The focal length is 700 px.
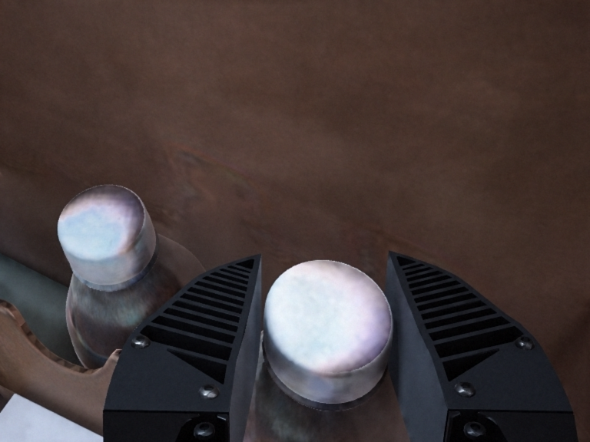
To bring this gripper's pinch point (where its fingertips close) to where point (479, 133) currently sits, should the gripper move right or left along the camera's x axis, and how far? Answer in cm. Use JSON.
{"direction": "right", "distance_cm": 4.4}

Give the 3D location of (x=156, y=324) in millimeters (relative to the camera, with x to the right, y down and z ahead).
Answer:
(-29, 22, 147)

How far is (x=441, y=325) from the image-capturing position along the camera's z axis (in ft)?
0.489

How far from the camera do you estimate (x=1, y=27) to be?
270mm

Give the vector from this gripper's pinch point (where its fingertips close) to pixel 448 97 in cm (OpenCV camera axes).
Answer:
(3.4, -5.3, 0.5)

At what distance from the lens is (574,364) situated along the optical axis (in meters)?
0.248

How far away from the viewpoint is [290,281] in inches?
6.64

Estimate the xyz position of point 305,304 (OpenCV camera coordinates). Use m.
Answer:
(0.002, 0.020, 0.165)

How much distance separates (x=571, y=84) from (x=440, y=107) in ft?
0.122

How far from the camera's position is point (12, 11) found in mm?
259

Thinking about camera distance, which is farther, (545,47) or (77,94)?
(77,94)

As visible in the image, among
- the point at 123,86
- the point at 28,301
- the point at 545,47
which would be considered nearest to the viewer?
the point at 545,47

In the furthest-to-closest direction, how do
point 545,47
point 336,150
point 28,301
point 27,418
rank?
point 28,301 → point 27,418 → point 336,150 → point 545,47

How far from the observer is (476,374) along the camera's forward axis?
13.1cm

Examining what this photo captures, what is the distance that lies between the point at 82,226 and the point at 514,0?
0.534 ft

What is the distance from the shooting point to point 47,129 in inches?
12.52

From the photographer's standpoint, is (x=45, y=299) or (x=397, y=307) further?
(x=45, y=299)

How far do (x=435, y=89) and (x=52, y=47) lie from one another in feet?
0.503

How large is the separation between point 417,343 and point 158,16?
0.137 meters

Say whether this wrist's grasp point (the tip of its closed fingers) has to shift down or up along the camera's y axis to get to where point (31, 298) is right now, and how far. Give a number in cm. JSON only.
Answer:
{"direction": "down", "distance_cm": 3.4}

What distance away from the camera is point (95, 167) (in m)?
0.325

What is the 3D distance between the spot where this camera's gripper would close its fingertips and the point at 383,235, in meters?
0.078

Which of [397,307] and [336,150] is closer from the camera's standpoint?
[397,307]

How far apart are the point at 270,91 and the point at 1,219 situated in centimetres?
28.6

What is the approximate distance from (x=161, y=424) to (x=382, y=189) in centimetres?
13.5

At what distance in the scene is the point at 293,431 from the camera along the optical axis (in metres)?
0.183

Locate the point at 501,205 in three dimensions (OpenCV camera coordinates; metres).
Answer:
(0.062, -0.005, 0.211)
